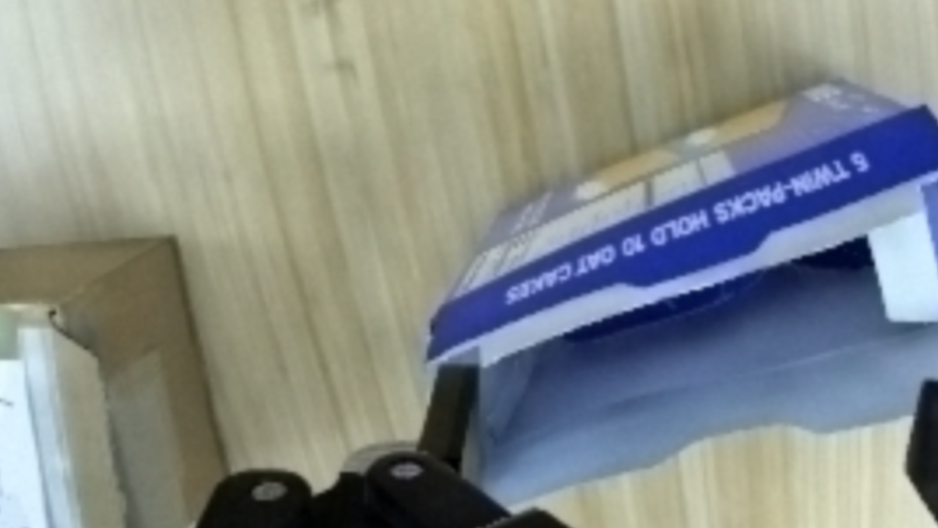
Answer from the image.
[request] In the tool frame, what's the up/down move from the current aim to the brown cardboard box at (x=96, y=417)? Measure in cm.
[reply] 8.6 cm down
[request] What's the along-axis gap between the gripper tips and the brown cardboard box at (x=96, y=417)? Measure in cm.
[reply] 14.6 cm
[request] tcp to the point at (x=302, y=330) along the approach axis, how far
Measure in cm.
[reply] 26.1 cm
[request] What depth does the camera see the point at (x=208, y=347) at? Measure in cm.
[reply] 45.8 cm
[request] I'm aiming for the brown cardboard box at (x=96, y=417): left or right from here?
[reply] left
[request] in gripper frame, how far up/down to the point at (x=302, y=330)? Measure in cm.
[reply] 8.8 cm down
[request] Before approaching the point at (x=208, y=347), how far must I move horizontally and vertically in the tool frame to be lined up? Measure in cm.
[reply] 23.2 cm left, then 10.2 cm down
